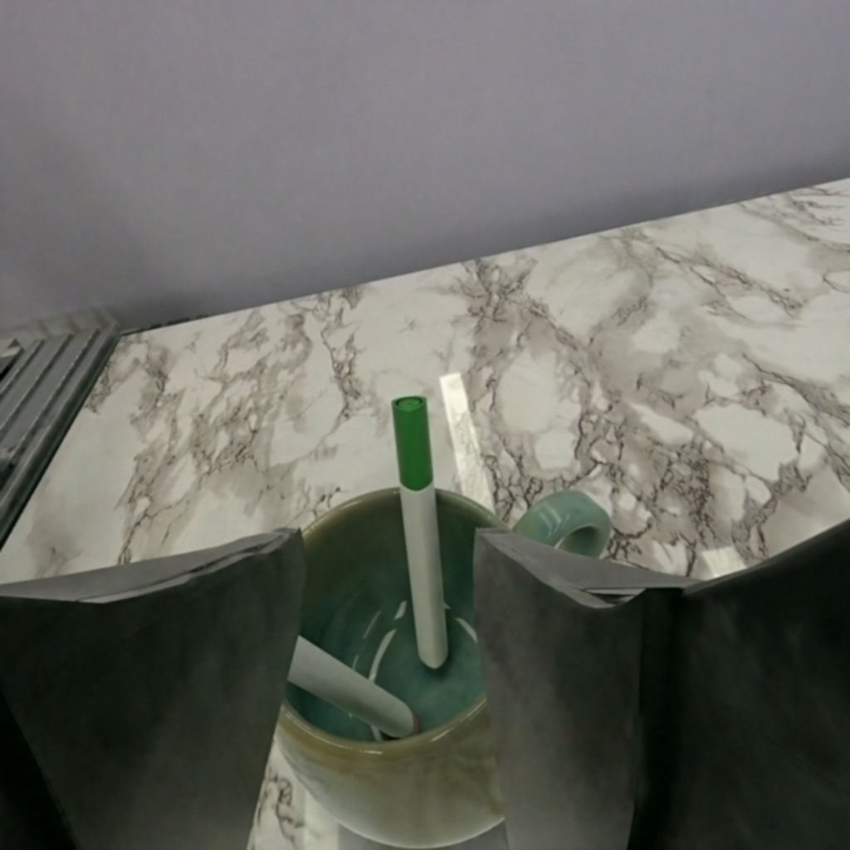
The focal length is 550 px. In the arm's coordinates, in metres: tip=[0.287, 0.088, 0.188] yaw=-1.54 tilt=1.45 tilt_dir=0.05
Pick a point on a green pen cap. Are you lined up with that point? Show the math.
Green pen cap: at (410, 462)
Going straight down, the gripper lands at: (481, 750)
Error right in the image: about -0.008 m
Error up in the image: about 0.059 m
Image right, in the arm's axes = (cos(yaw), sin(yaw)) = (cos(-1.54), sin(-1.54)) = (0.031, -1.000)
Image up, in the arm's axes = (-sin(yaw), cos(yaw)) = (1.000, 0.031)
Move = error right * image right + error up * image up = -0.008 * (0.031, -1.000) + 0.059 * (1.000, 0.031) = (0.059, 0.010) m
New position = tip + move = (0.287, 0.088) + (0.059, 0.010) = (0.346, 0.098) m
Distance to move = sqrt(0.059^2 + 0.010^2) = 0.060 m
Lined up (within 0.02 m)? 0.060 >= 0.02, so no
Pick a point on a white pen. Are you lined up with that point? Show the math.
White pen: at (351, 686)
Going straight down, the gripper lands at: (481, 750)
Error right in the image: about -0.037 m
Error up in the image: about 0.007 m
Image right, in the arm's axes = (cos(yaw), sin(yaw)) = (cos(-1.54), sin(-1.54)) = (0.031, -1.000)
Image up, in the arm's axes = (-sin(yaw), cos(yaw)) = (1.000, 0.031)
Move = error right * image right + error up * image up = -0.037 * (0.031, -1.000) + 0.007 * (1.000, 0.031) = (0.006, 0.037) m
New position = tip + move = (0.287, 0.088) + (0.006, 0.037) = (0.293, 0.125) m
Distance to move = sqrt(0.006^2 + 0.037^2) = 0.037 m
Lined up (within 0.02 m)? 0.037 >= 0.02, so no
